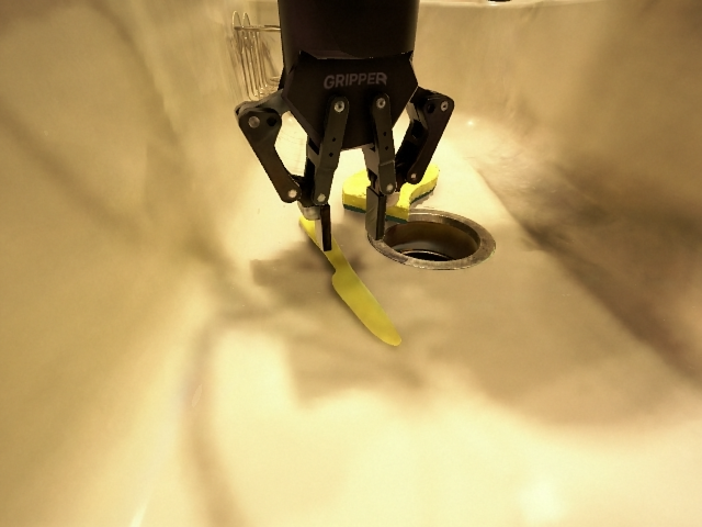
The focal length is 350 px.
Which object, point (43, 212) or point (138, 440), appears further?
point (138, 440)

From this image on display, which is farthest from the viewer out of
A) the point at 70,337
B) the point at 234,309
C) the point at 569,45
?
the point at 569,45

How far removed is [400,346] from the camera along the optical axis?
20.3 cm

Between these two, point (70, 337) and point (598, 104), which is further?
point (598, 104)

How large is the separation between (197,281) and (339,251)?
4.22 inches

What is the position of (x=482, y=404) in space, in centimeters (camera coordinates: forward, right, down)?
(17.0, 6.3, 6.8)

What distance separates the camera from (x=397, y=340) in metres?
0.20

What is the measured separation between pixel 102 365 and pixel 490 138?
55.1cm

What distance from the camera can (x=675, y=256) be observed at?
25.8 centimetres

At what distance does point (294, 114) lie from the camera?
20.3 cm

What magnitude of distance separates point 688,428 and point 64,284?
262mm

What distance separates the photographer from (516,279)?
264 millimetres

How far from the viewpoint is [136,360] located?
0.499 feet

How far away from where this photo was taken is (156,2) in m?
0.21

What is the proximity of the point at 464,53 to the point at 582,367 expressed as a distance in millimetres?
519

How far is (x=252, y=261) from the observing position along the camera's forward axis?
26.5cm

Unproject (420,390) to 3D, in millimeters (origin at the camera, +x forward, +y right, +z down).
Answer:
(176, 35, 63)
